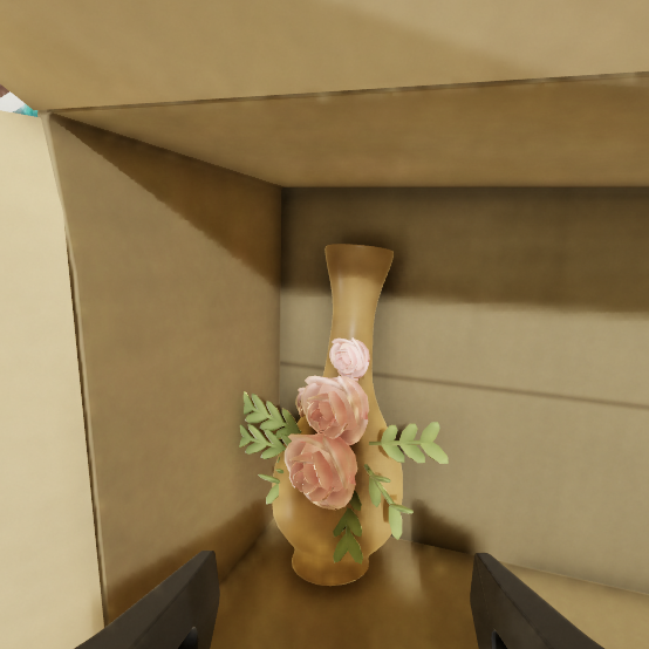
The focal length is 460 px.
Prompt: Work out how far the pink flower vase at 337,425 is from the camera's viewpoint. Use a full sentence.
Response: Measured from the camera, the pink flower vase at 337,425 is 13.8 centimetres away.

Prompt: Can you tell how far the surface at 528,439 is from the camera? Use a full sentence.
Response: In this image, the depth of the surface at 528,439 is roughly 16.3 centimetres.

Prompt: Estimate how far from the lens the surface at 69,628 is. Use a full sentence.
Response: The surface at 69,628 appears at a camera distance of 10.3 centimetres.

Prompt: I want to know how far the surface at 25,471 is from the camera. Use a full sentence.
Response: The surface at 25,471 has a depth from the camera of 9.3 centimetres.

Prompt: Farther one, the surface at 82,569 or the surface at 417,288? Use a full sentence.
Response: Depth comparison of the surface at 82,569 and the surface at 417,288: the farther is the surface at 417,288.

Prompt: Where along the depth axis is the surface at 190,393, counting from the camera? Use a full sentence.
Response: The surface at 190,393 is at a depth of 13.4 centimetres.

Prompt: For this image, determine the depth of the surface at 132,627. Use a full sentence.
Response: As far as I can tell, the surface at 132,627 is 6.7 centimetres from the camera.

